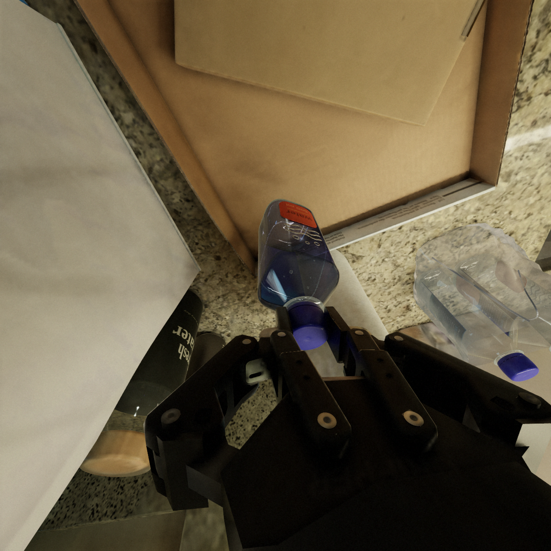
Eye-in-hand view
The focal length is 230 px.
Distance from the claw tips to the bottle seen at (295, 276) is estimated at 1.2 in.
